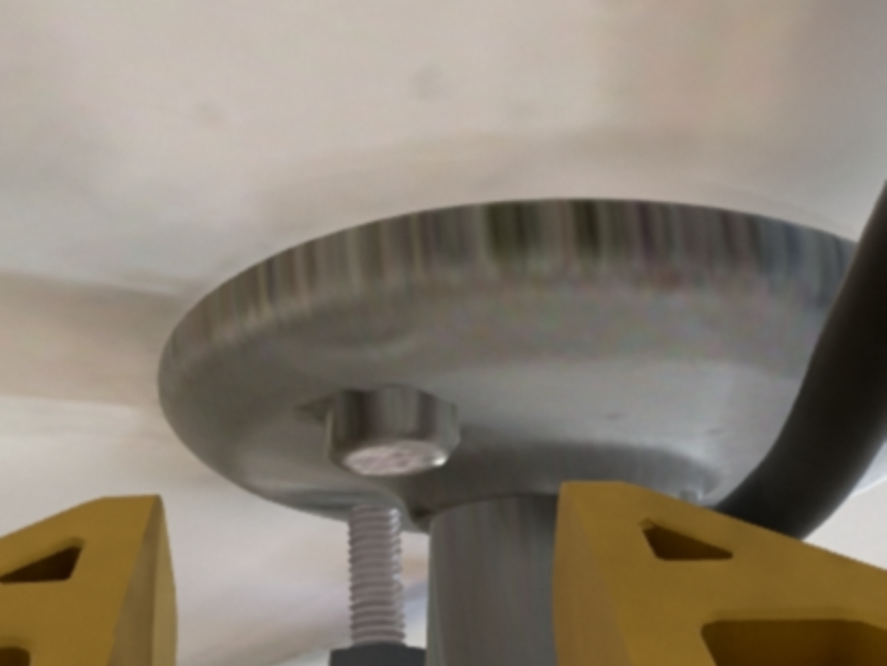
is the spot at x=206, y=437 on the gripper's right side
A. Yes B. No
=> B
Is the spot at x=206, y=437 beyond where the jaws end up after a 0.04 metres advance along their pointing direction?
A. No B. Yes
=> A
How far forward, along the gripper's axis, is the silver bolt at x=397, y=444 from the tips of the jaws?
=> 10 millimetres
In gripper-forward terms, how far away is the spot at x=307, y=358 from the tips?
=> 14 millimetres
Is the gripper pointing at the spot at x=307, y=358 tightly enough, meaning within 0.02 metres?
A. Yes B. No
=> A
